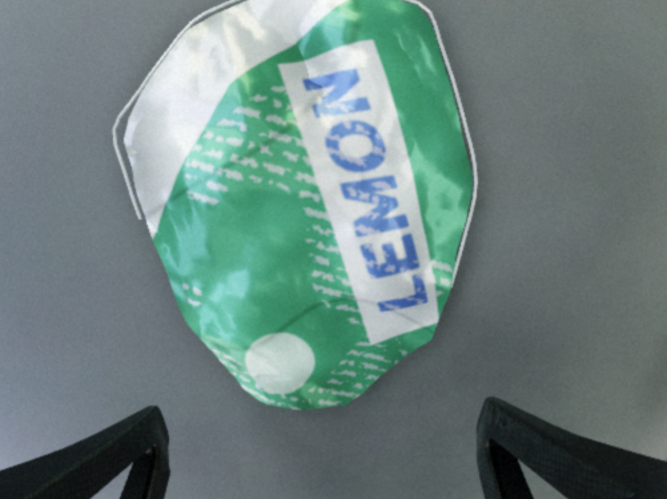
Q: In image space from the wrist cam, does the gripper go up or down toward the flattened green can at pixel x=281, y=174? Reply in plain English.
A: The gripper should go up.
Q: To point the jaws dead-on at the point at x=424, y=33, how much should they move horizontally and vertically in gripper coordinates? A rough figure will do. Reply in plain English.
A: The gripper should go 0.03 m to the right and 0.11 m up.
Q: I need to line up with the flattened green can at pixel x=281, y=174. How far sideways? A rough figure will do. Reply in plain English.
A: It's 0.01 m to the left.
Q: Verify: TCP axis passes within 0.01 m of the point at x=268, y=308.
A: no
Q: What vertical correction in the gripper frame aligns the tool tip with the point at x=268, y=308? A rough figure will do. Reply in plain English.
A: The TCP, moving up or down in the gripper's frame to center on the point at x=268, y=308, needs to go 0.03 m up.
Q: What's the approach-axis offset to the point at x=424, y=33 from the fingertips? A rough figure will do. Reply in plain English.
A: Something like 0.03 m.
